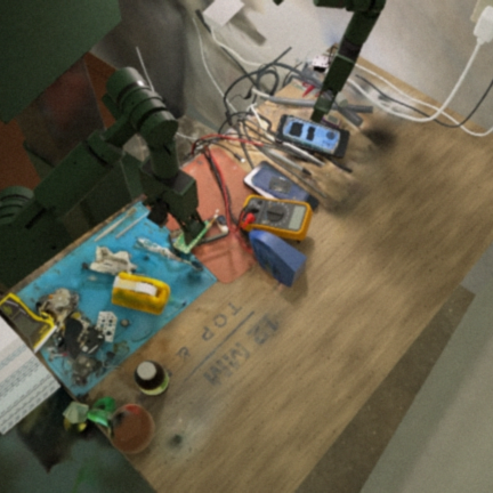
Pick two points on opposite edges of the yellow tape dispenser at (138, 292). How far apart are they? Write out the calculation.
Physical span ≈ 10.7 cm
Opposite edges: (113, 286), (167, 300)
Span in pixels = √((167 − 113)² + (300 − 286)²) = 56 px
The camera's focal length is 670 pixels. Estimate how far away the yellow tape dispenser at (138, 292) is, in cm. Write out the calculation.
Depth = focal length × physical span / span in pixels = 670 × 10.7 / 56 = 128.0 cm
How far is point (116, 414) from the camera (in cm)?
118.1
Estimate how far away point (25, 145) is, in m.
1.463
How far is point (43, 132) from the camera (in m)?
1.331
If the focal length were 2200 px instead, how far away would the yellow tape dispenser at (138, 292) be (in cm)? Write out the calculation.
Depth = focal length × physical span / span in pixels = 2200 × 10.7 / 56 = 420.4 cm
